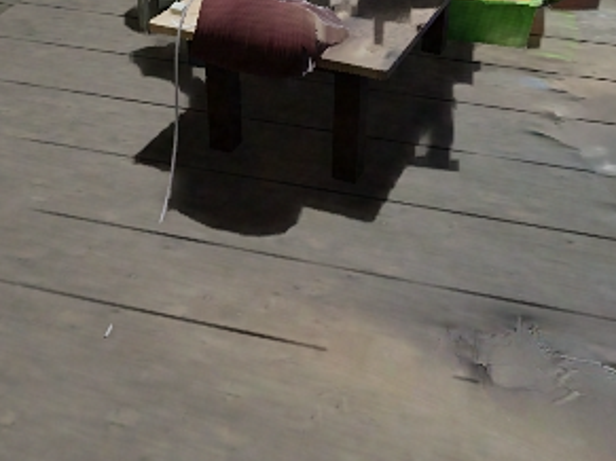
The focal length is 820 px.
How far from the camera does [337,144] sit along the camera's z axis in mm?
1530

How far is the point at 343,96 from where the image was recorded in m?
1.463

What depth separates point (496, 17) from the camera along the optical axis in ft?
6.432

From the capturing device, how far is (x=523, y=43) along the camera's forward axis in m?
1.991

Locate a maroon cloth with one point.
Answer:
(240,26)

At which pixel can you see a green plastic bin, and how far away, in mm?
[462, 15], 1982 mm
